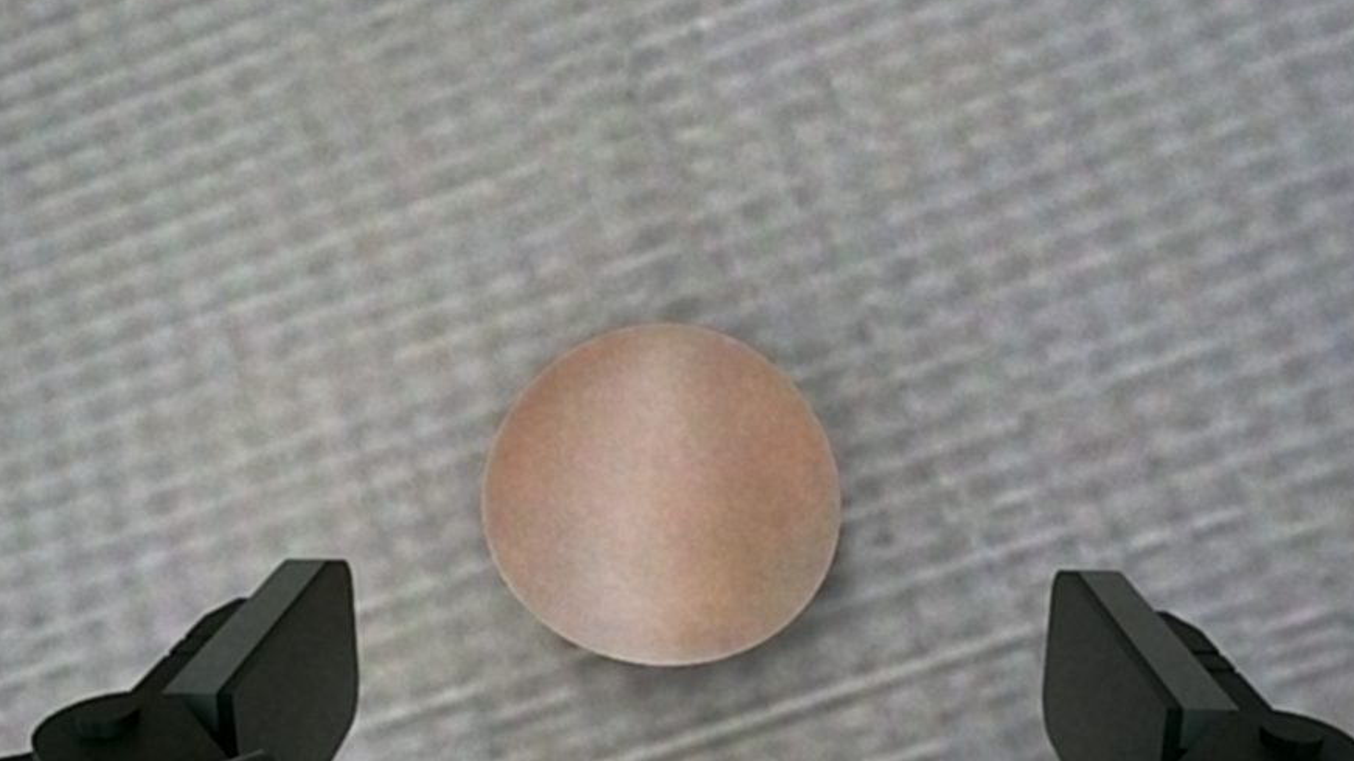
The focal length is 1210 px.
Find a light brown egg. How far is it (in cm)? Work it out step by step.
Location: (593, 468)
Edge pixels: (481, 493), (839, 493)
Size in the image = 839 - 481 = 358 px
Physical size: about 6.0 cm
Depth = focal length * physical size / size in the image = 1210 * 6.0 / 358 = 20.3 cm
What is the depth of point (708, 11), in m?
0.266
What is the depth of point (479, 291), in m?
0.264
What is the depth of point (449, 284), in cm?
26.5
